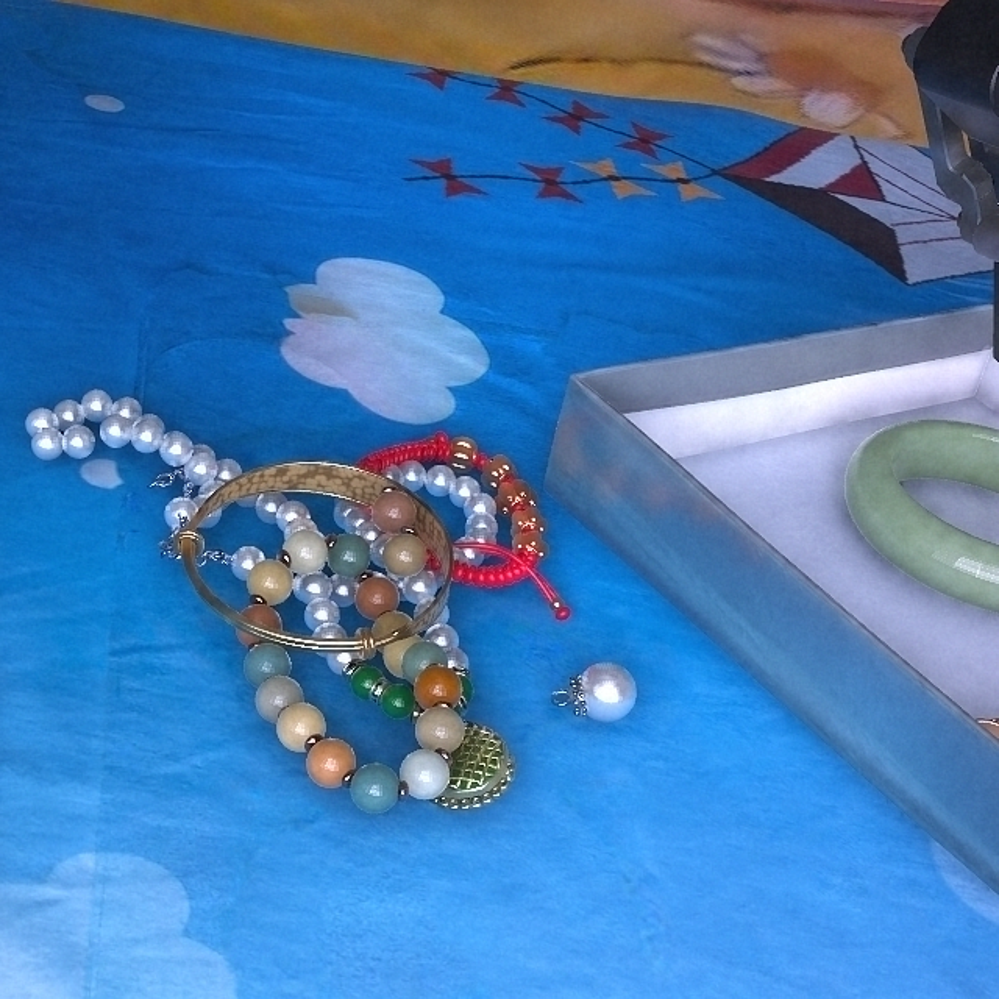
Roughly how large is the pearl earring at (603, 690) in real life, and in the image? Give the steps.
Physical span ≈ 1.5 cm
Endpoints: (569, 683), (635, 698)
Span in the image = √((635 - 569)² + (698 - 683)²) = 68 px
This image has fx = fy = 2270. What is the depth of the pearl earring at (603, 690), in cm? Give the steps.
Depth = focal length · physical span / span in the image = 2270 · 1.5 / 68 = 50.1 cm
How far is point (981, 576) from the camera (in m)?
0.584
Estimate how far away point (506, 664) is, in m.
0.530
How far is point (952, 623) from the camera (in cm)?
58.6
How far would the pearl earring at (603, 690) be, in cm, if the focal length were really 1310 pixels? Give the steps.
Depth = focal length · physical span / span in the image = 1310 · 1.5 / 68 = 28.9 cm
